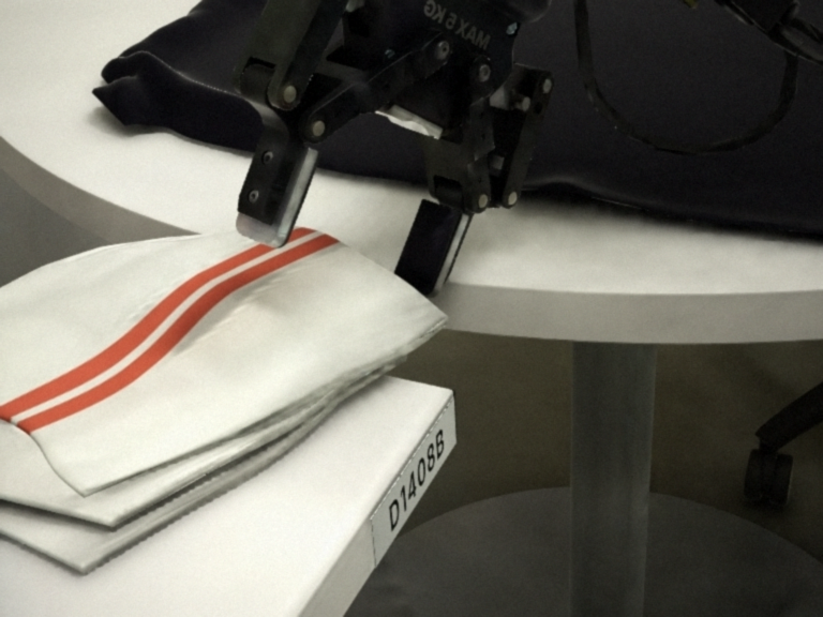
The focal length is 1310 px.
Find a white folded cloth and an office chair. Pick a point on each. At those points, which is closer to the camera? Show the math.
White folded cloth: pixel (234, 319), depth ≈ 49.1 cm
Office chair: pixel (805, 412), depth ≈ 150.5 cm
Depths: 49.1 < 150.5
Closer to the camera: white folded cloth
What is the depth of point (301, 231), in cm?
54.2
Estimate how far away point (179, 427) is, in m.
0.453
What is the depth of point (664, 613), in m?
1.340
